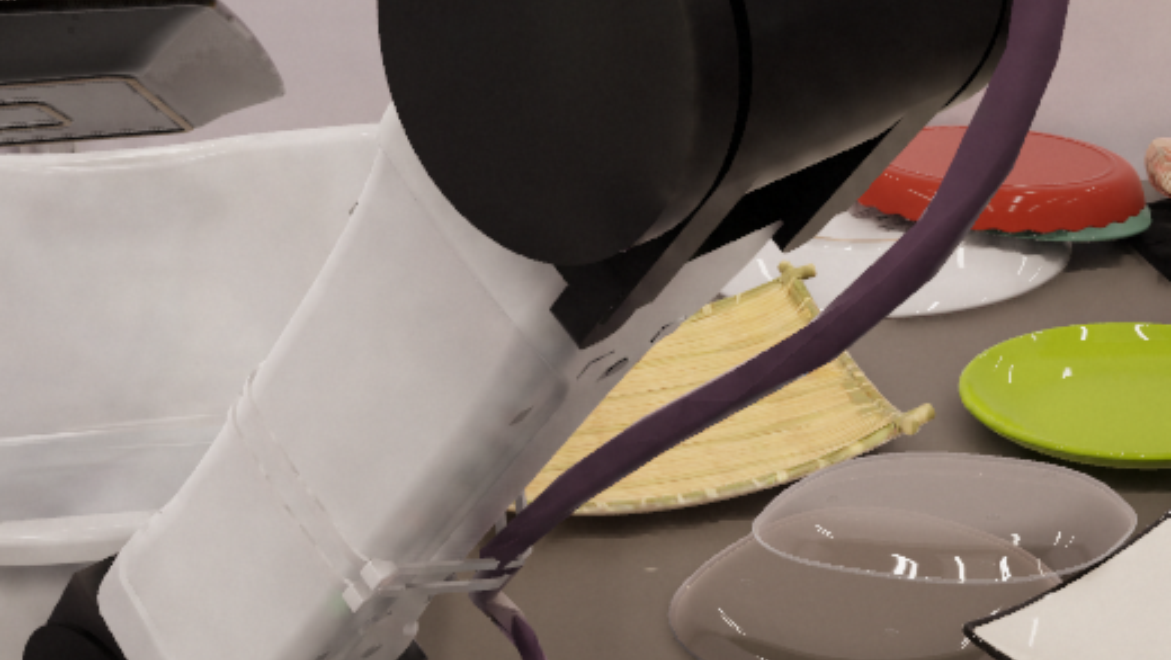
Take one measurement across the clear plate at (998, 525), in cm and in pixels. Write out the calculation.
Actual size ~ 14.8 cm
Opposite edges: (754, 518), (1137, 518)
Apparent size = 1137 - 754 = 383 px
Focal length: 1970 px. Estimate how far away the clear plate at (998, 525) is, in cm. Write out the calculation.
Depth = focal length * actual size / apparent size = 1970 * 14.8 / 383 = 76.1 cm
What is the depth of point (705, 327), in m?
1.02
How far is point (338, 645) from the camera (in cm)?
43.1
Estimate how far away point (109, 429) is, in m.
0.99
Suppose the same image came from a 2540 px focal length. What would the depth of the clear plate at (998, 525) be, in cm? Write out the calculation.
Depth = focal length * actual size / apparent size = 2540 * 14.8 / 383 = 98.2 cm
